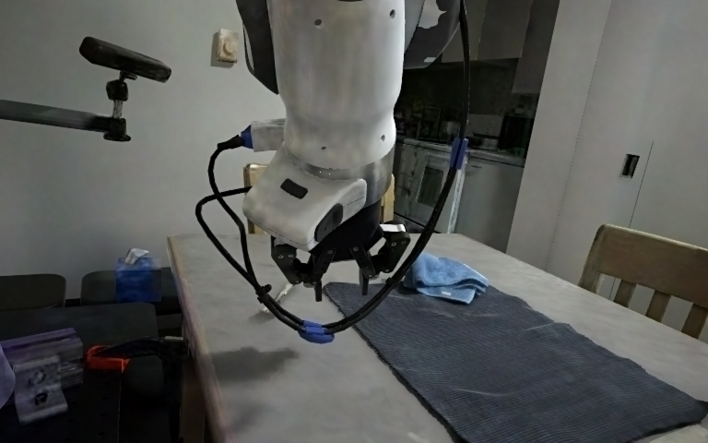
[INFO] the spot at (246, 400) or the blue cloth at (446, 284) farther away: The blue cloth at (446, 284)
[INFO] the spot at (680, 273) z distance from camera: 32 inches
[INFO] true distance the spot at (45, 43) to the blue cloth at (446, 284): 57 inches
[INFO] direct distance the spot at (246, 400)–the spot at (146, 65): 23 inches
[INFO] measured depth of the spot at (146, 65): 29 inches
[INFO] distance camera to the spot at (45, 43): 55 inches
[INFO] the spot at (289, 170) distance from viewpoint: 13 inches
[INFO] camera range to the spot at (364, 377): 20 inches
